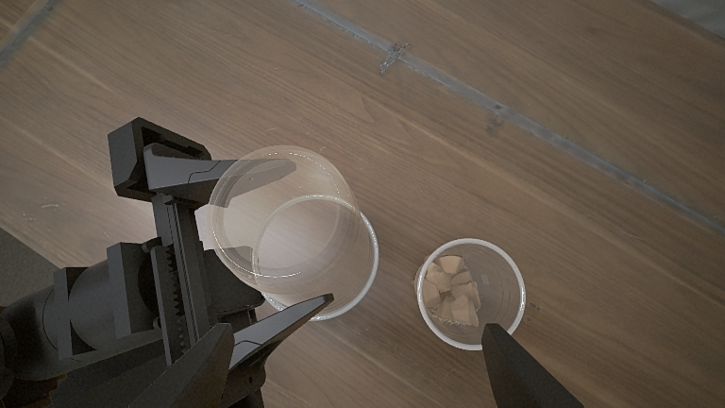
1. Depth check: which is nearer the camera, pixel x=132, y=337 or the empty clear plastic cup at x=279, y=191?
empty clear plastic cup at x=279, y=191
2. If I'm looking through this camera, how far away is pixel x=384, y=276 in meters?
0.420
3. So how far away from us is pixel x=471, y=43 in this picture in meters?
0.475
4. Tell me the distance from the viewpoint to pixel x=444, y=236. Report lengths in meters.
0.429
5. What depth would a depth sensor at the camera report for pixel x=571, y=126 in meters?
0.456
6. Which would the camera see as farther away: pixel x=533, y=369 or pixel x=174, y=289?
pixel x=174, y=289
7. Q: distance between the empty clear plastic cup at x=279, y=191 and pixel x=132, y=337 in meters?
0.125
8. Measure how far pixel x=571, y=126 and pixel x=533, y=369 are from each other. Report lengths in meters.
0.457
